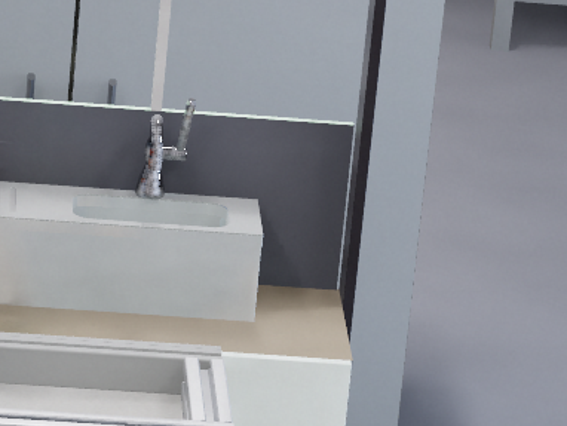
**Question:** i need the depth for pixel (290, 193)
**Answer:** About 446 centimeters.

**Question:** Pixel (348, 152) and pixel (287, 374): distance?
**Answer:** Just about 28 centimeters.

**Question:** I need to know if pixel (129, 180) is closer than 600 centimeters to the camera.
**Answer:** yes

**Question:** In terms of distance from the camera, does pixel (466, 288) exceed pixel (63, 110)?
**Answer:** yes

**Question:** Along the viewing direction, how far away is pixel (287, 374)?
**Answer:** Roughly 430 centimeters.

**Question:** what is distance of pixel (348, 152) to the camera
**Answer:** Somewhere near 445 centimeters.

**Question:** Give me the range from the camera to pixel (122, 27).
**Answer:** Close to 495 centimeters.

